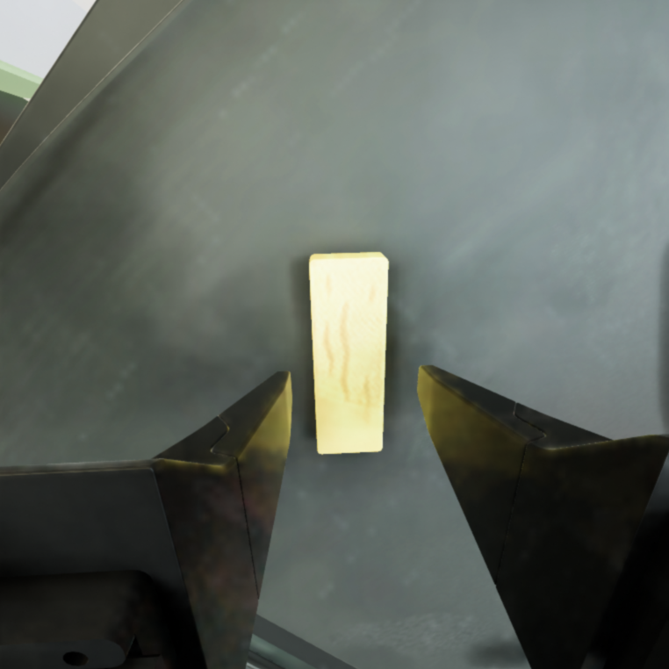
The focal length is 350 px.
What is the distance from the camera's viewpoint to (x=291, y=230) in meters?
0.117

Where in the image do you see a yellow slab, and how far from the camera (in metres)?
[347, 429], 0.135 metres

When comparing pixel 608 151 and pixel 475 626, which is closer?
pixel 608 151

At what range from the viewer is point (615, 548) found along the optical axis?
0.046m

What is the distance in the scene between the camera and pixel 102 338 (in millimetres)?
128

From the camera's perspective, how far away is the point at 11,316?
124mm

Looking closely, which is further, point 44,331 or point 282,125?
point 44,331

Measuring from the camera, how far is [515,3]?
98 millimetres

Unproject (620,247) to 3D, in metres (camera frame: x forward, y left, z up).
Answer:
(0.124, -0.100, 0.031)

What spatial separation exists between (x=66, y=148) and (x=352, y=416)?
0.414ft

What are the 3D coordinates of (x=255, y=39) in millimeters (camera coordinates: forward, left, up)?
(98, 22, 82)

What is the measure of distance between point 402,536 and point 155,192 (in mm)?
180

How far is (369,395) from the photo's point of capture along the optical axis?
0.130 m

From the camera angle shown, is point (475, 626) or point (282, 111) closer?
point (282, 111)

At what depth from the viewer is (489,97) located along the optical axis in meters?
0.105

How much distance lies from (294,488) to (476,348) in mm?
99

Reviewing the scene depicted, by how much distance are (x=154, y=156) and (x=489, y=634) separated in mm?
286

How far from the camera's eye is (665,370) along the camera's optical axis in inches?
5.63
